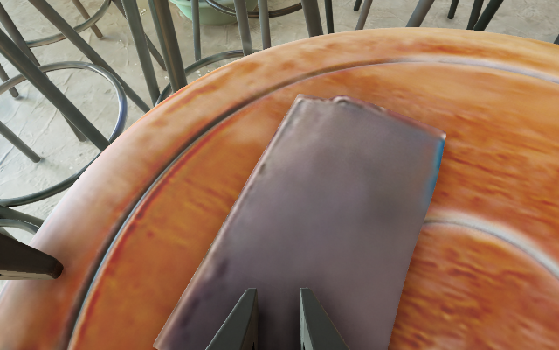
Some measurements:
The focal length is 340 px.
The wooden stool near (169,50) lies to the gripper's left.
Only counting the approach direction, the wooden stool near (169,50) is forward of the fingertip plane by 15 in.
